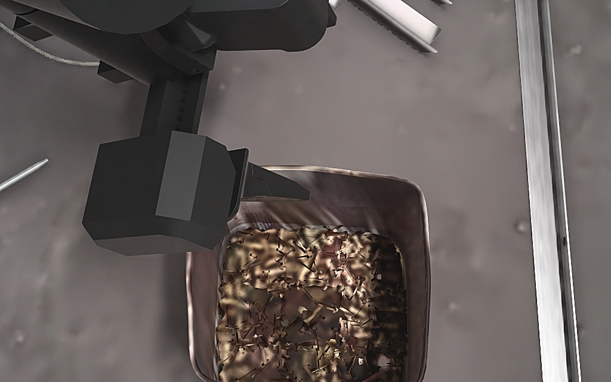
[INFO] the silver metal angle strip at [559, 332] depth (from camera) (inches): 24.0
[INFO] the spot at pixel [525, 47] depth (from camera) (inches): 26.5
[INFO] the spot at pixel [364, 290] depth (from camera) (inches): 22.0
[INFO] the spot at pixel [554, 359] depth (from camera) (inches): 23.8
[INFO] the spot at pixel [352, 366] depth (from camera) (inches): 21.5
